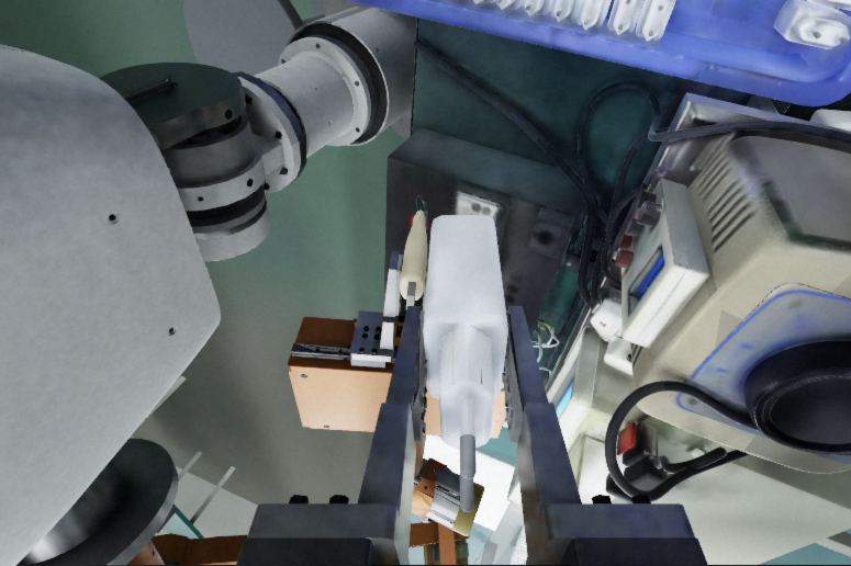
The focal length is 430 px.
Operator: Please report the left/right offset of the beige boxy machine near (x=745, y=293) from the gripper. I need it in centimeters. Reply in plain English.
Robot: It comes to 17.1 cm right.
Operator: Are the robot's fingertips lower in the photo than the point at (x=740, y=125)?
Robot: Yes.
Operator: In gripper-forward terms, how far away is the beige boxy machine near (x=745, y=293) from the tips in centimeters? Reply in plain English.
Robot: 8.9 cm or so.
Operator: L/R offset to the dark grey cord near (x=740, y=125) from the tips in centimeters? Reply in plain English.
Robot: Should be 21.8 cm right.
